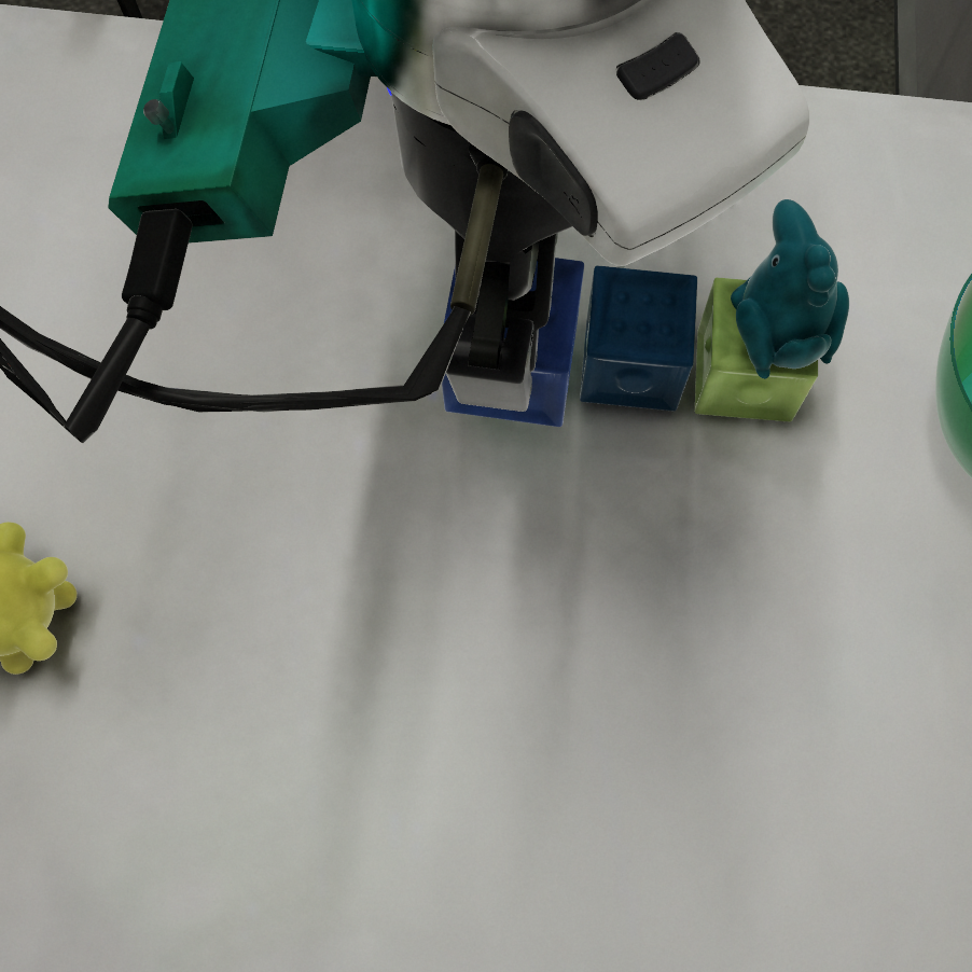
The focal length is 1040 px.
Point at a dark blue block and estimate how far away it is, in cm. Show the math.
Location: (640, 349)
Endpoints: (633, 407), (647, 270)
Apparent size = √((647 - 633)² + (407 - 270)²) = 138 px
Real size ≈ 7.4 cm
Distance = focal length × real size / apparent size = 1040 × 7.4 / 138 = 55.8 cm
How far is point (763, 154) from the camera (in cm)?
25.6
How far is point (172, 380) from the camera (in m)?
0.570
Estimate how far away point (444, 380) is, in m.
0.444
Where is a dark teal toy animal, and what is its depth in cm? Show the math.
Location: (782, 332)
Endpoints: (772, 228), (806, 366)
Apparent size = √((806 - 772)² + (366 - 228)²) = 142 px
Real size ≈ 6.8 cm
Distance = focal length × real size / apparent size = 1040 × 6.8 / 142 = 49.8 cm
